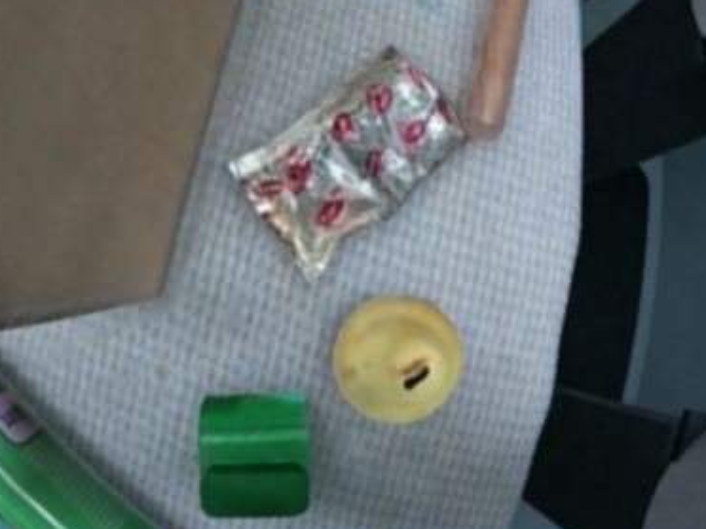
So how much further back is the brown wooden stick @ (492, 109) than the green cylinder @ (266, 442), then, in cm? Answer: Just about 4.9 centimetres.
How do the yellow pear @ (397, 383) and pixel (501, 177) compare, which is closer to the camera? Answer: It looks like the yellow pear @ (397, 383) is nearer.
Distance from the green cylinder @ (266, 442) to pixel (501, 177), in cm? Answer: Approximately 23.6 centimetres.
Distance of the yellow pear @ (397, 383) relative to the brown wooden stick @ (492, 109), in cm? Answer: Approximately 19.2 centimetres.
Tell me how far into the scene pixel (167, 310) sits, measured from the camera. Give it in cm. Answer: It's about 28.6 centimetres away.
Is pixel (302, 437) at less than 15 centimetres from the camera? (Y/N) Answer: N
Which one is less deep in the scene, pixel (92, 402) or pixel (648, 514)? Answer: Pretty sure it's pixel (92, 402).
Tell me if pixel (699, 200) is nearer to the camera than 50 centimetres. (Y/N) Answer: N
